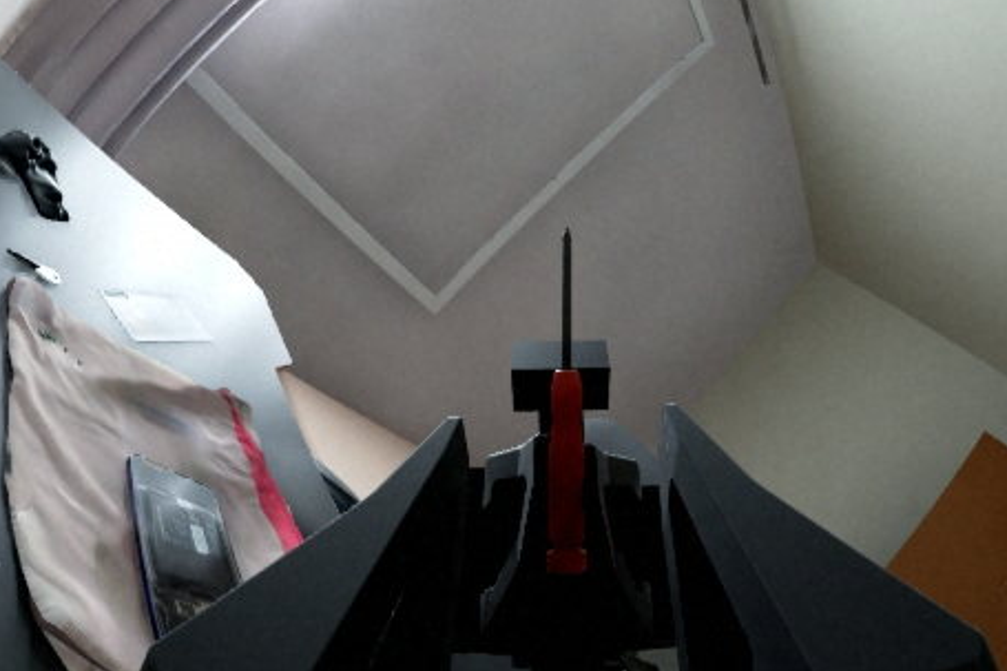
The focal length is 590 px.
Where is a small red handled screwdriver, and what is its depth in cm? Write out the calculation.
Position in the image: (572, 486)
Edge pixels: (566, 228), (566, 573)
Span in pixels = 573 - 228 = 345 px
Physical span ≈ 7.9 cm
Distance from the camera = focal length × physical span / span in pixels = 590 × 7.9 / 345 = 13.5 cm
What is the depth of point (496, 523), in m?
0.191
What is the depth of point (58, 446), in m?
0.235
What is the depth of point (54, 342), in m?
0.297
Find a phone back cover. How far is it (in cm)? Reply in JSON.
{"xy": [133, 313], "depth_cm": 44.1}
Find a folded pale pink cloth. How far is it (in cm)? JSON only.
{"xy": [118, 384], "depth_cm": 34.2}
